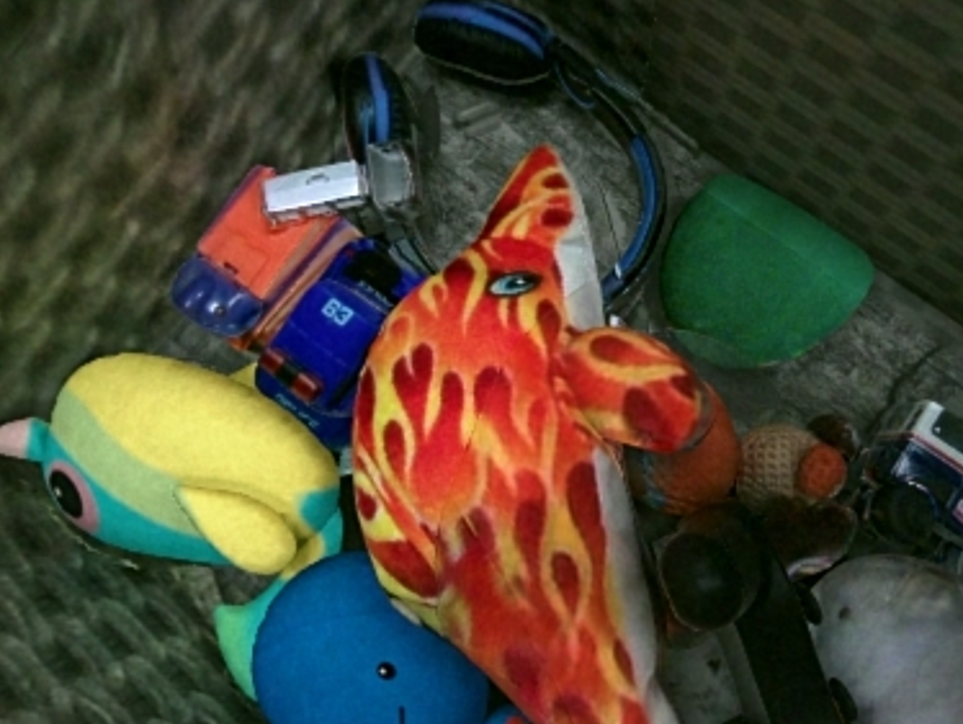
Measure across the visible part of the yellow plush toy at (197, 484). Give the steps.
Actual span ≈ 8.7 cm
Edges: (136, 550), (275, 402)
Apparent span = √((275 − 136)² + (550 − 402)²) = 203 px
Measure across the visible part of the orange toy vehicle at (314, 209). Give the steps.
Actual span ≈ 11.3 cm
Edges: (191, 319), (392, 141)
Apparent span = √((392 − 191)² + (319 − 141)²) = 268 px
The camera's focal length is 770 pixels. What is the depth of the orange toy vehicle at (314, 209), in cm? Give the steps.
Distance = focal length × actual span / apparent span = 770 × 11.3 / 268 = 32.5 cm
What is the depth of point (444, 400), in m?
0.262
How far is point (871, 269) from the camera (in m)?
0.377
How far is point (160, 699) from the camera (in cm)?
27.8
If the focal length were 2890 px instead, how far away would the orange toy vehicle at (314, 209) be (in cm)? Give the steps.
Distance = focal length × actual span / apparent span = 2890 × 11.3 / 268 = 121.9 cm
